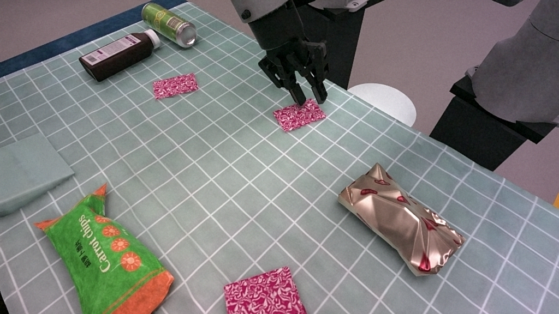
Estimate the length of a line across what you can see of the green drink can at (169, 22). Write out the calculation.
Actual size ≈ 5.5 cm
Opposite edges: (163, 34), (175, 14)
Size in the image = √((175 - 163)² + (34 - 14)²) = 23 px
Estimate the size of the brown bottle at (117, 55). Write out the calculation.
Actual size ≈ 14.9 cm
Opposite edges: (86, 71), (150, 39)
Size in the image = √((150 - 86)² + (71 - 39)²) = 72 px
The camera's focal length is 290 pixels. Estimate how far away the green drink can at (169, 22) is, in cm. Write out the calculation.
Depth = focal length × actual size / size in the image = 290 × 5.5 / 23 = 69.3 cm
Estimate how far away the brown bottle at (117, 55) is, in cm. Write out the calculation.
Depth = focal length × actual size / size in the image = 290 × 14.9 / 72 = 60.0 cm
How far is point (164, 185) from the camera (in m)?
0.454
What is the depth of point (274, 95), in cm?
57.4
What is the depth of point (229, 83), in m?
0.597
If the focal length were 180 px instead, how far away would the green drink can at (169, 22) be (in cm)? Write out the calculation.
Depth = focal length × actual size / size in the image = 180 × 5.5 / 23 = 43.0 cm
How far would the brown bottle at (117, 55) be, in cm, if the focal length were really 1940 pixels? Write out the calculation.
Depth = focal length × actual size / size in the image = 1940 × 14.9 / 72 = 401.5 cm
